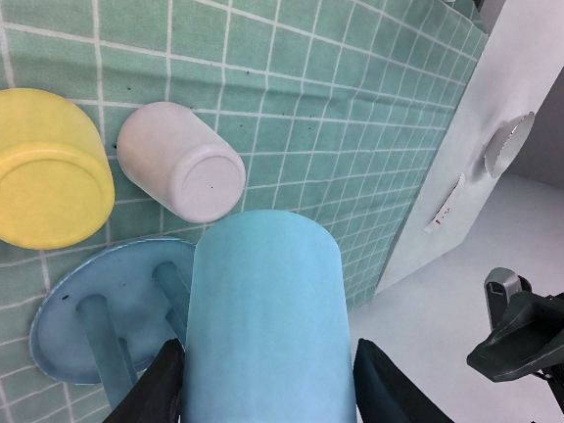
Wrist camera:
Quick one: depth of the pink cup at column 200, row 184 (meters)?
About 0.178 meters
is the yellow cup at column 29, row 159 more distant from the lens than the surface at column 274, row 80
No
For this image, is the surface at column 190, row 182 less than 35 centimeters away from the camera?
Yes
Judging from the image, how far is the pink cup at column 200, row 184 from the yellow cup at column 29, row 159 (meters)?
About 0.086 meters
